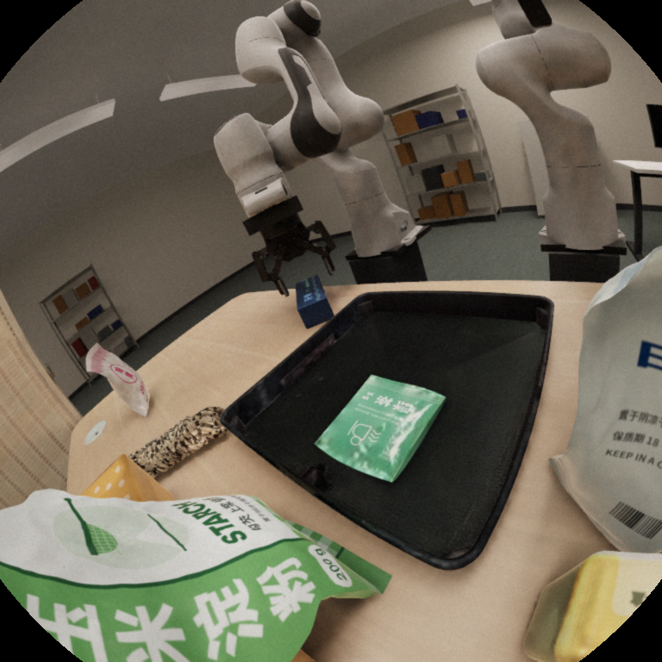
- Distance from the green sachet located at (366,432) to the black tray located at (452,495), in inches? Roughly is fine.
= 4
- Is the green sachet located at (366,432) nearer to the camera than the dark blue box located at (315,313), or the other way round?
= green sachet
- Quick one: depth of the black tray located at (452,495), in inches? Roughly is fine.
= 6
